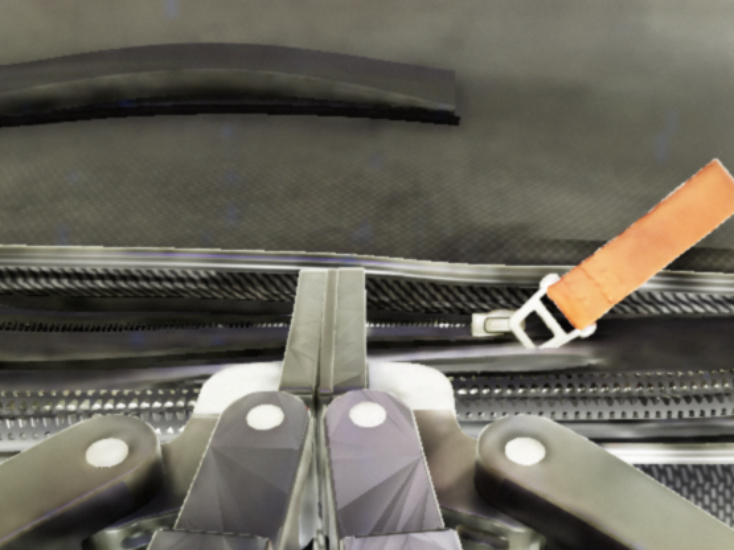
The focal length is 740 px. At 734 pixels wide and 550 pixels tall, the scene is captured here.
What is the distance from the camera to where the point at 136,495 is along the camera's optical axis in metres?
0.09

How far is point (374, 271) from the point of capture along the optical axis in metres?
0.15

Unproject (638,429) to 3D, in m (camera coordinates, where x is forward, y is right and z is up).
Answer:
(0.142, 0.051, -0.029)

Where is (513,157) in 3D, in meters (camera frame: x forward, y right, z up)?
(0.193, 0.038, 0.031)

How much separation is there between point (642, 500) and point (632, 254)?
3.05 inches

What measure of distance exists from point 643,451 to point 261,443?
0.276 feet

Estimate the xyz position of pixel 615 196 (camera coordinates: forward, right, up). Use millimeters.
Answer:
(181, 61, 19)

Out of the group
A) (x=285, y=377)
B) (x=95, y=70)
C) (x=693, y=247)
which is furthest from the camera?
(x=95, y=70)

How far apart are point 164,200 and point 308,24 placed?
0.380ft

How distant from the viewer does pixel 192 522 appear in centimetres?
7.8

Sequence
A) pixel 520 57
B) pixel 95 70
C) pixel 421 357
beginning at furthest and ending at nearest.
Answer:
pixel 520 57 > pixel 95 70 > pixel 421 357

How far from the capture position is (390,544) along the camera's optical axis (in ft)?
0.23

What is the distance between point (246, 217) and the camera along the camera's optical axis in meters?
0.17

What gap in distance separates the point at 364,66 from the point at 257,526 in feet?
0.55

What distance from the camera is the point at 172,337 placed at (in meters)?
0.15

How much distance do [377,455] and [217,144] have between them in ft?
0.41

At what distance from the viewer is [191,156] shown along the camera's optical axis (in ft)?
0.61

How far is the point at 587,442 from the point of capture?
0.289 feet

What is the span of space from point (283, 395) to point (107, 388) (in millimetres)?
59

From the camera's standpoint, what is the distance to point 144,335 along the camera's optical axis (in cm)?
15.3

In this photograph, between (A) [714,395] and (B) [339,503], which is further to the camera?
(A) [714,395]

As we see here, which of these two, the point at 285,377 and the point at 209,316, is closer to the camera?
the point at 285,377

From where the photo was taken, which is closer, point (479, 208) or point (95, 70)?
point (479, 208)
